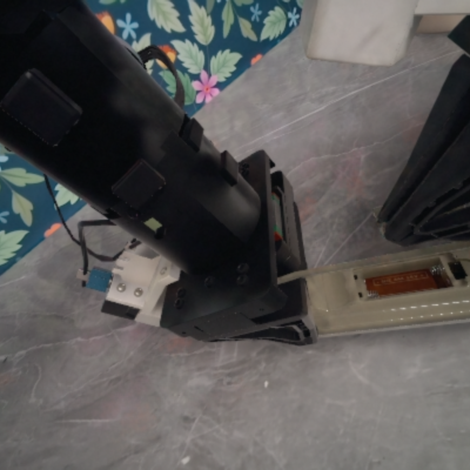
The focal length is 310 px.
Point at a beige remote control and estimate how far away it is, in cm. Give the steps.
Location: (341, 297)
Endpoints: (393, 253), (401, 328)
Span in the image = sqrt((401 - 393)**2 + (328 - 253)**2) = 75 px
True span ~ 4.9 cm
Depth = focal length * true span / span in the image = 310 * 4.9 / 75 = 20.3 cm
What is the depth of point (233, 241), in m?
0.14
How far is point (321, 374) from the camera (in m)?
0.20
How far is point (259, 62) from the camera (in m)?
0.58
